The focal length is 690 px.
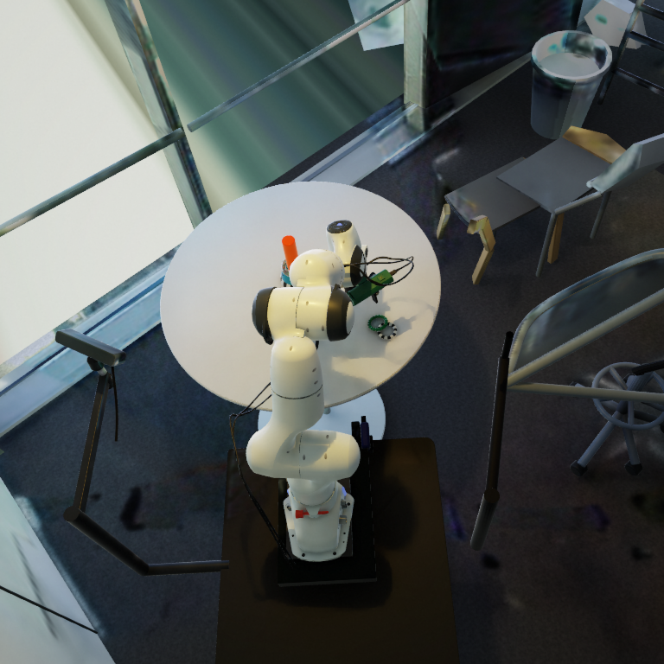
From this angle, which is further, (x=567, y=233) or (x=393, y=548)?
(x=567, y=233)

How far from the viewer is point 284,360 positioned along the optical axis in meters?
1.383

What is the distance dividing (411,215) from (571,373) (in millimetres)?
1168

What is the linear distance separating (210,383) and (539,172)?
72.37 inches

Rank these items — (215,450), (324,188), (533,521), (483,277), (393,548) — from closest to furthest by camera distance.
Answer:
(393,548) → (324,188) → (533,521) → (215,450) → (483,277)

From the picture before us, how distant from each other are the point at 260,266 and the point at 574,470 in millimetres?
1516

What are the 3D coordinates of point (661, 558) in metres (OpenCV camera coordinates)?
(1.239, 0.853, 2.597)

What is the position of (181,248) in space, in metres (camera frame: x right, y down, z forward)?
(-0.514, -0.286, 2.369)

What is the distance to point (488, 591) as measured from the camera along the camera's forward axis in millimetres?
2590

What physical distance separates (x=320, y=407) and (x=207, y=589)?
1.559 metres

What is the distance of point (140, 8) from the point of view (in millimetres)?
2470

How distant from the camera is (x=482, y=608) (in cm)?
256.2

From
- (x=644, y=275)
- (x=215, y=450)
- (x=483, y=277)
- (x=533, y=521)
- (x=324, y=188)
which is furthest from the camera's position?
(x=483, y=277)

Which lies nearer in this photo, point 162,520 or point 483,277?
point 162,520

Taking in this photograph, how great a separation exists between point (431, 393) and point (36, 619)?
5.732ft

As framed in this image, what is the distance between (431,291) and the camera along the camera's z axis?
217.8cm

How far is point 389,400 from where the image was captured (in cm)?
305.3

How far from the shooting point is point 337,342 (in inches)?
83.00

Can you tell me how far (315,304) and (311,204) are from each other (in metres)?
1.085

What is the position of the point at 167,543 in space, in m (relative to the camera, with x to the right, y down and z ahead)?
(-0.667, 0.856, 2.800)

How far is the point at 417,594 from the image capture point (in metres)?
1.740

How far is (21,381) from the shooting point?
3.253 meters

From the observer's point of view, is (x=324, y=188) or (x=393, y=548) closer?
(x=393, y=548)
